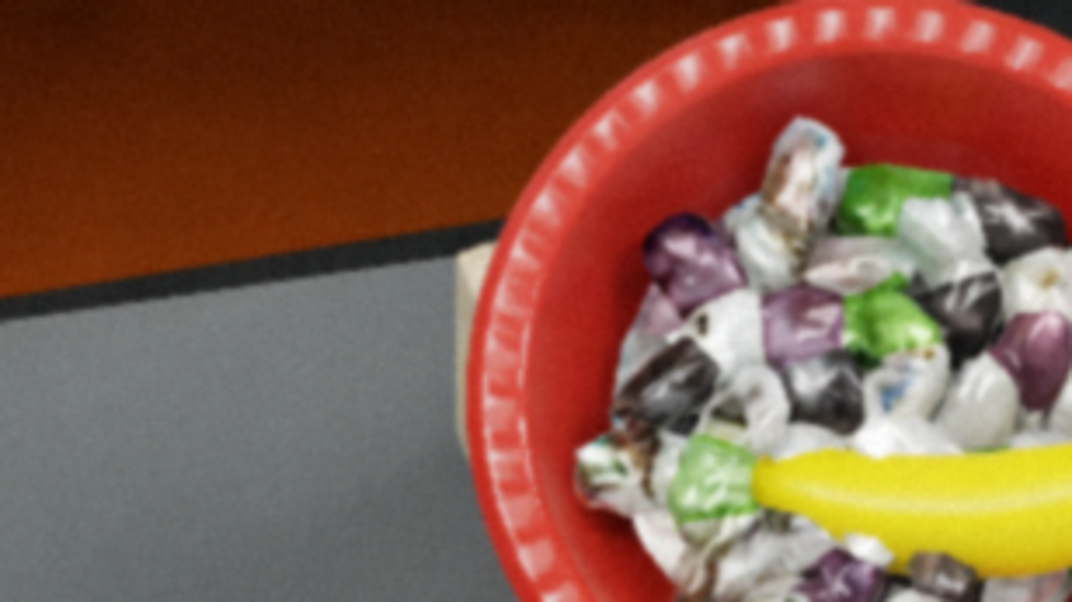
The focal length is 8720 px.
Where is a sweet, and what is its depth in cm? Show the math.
Pixel: (763, 412)
Endpoints: (710, 453), (786, 377)
Apparent size = sqrt((786 - 710)**2 + (453 - 377)**2) = 107 px
True size ~ 2.4 cm
Depth = focal length * true size / apparent size = 8720 * 2.4 / 107 = 195.6 cm
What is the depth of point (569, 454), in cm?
186.0
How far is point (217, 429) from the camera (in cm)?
202.3
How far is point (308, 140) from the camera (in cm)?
280.5
